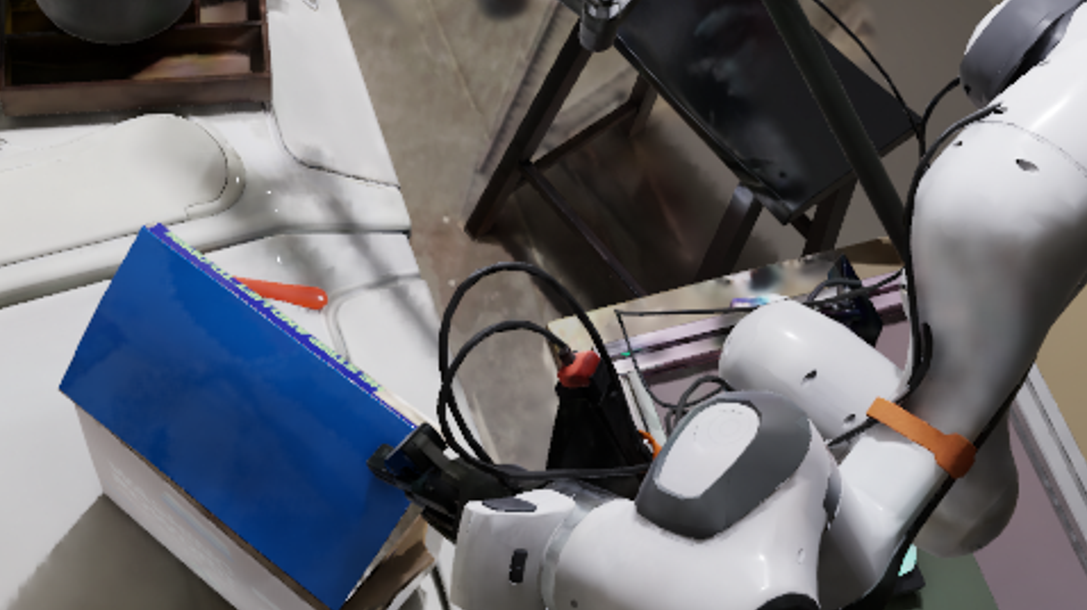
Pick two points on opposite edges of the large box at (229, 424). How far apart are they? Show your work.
Actual size ~ 32.8 cm
Edge pixels: (95, 309), (418, 585)
Size in pixels = sqrt((418 - 95)**2 + (585 - 309)**2) = 425 px
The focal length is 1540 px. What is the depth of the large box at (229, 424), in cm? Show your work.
Distance = focal length * actual size / size in pixels = 1540 * 32.8 / 425 = 118.9 cm
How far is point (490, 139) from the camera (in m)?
2.705
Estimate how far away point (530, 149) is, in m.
2.359
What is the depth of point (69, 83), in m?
1.621
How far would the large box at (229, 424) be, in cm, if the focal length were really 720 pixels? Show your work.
Distance = focal length * actual size / size in pixels = 720 * 32.8 / 425 = 55.6 cm
